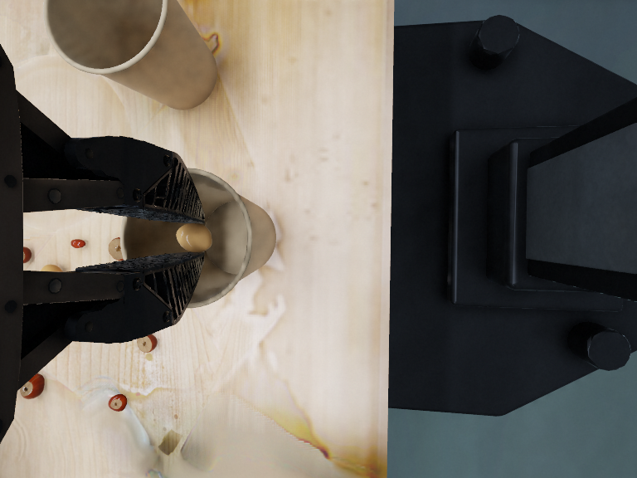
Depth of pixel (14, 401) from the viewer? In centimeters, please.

It's about 6.9 cm away.

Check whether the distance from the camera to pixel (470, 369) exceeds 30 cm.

yes

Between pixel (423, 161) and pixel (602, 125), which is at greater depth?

Pixel (423, 161) is the more distant one.

